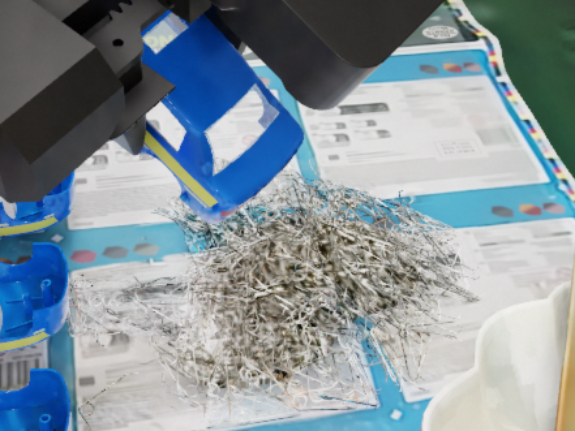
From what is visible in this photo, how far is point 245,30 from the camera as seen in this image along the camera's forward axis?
276 mm

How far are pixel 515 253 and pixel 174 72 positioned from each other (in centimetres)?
27.1

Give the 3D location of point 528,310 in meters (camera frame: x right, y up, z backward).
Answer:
(0.105, -0.041, -0.450)

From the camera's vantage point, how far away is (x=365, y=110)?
2.138 feet

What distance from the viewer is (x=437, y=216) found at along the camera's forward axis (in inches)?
22.78

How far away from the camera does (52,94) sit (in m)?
0.264

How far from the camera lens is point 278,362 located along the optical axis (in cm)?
49.1

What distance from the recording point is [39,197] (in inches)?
10.88

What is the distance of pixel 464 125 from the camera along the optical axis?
645 millimetres

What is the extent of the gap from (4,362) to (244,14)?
10.94 inches

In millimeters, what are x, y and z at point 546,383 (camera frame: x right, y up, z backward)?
(115, -74, -460)

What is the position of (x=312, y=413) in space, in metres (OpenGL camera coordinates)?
(0.011, -0.089, -0.475)

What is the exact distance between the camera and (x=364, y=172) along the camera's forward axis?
606 millimetres

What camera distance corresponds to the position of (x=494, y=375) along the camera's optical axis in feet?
1.480

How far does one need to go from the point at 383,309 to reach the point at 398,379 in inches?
1.75

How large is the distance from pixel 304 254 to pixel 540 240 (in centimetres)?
13.7
